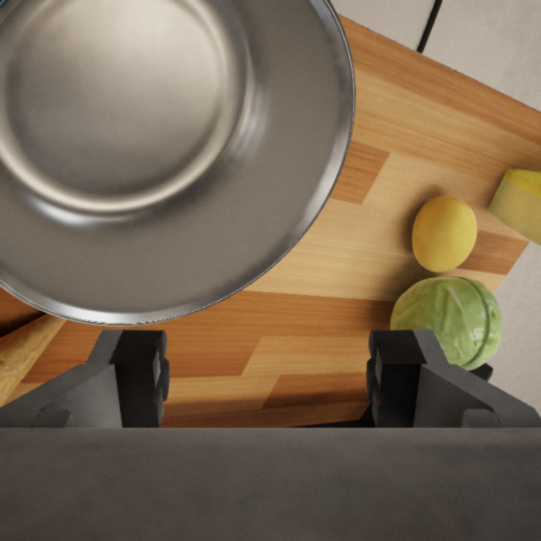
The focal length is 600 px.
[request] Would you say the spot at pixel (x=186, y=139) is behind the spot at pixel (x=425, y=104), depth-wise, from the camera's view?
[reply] no
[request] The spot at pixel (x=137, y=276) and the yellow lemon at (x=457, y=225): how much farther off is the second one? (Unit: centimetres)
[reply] 9.2 cm
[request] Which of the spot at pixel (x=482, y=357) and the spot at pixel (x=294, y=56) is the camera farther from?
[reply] the spot at pixel (x=482, y=357)
